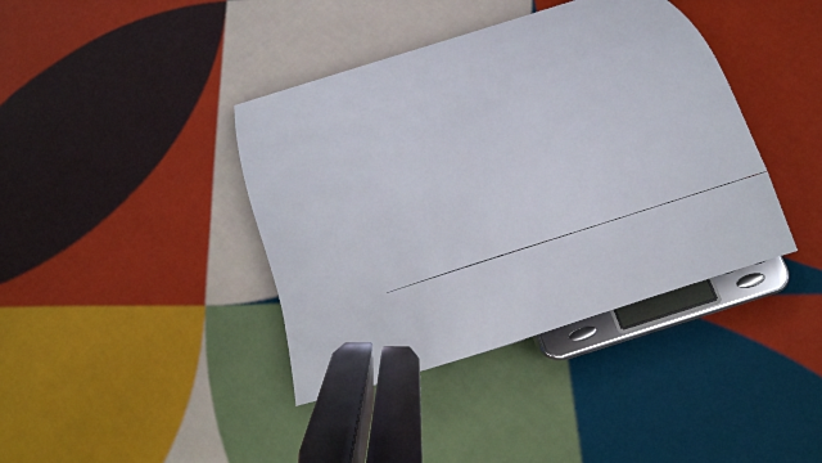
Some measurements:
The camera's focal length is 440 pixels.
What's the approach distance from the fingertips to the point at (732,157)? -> 82 mm
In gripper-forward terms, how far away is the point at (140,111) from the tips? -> 140 mm
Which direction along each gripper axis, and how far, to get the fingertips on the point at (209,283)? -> Left 86 mm, down 12 mm and forward 98 mm
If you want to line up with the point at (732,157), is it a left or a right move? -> Right
